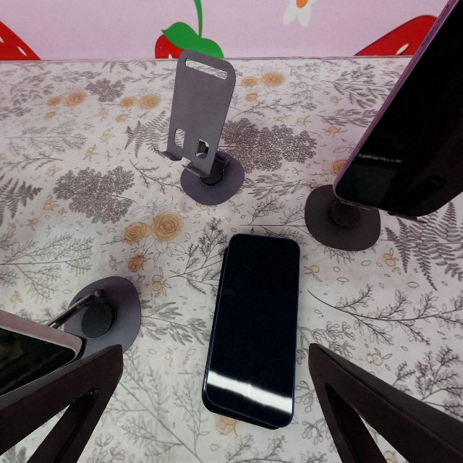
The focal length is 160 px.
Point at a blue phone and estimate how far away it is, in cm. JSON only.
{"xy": [259, 380], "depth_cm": 12.5}
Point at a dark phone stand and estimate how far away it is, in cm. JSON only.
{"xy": [352, 228], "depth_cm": 17.7}
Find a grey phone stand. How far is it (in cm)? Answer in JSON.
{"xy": [200, 111], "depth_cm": 13.3}
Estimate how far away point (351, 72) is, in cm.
25.7
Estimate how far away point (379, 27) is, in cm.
26.0
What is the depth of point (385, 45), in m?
0.278
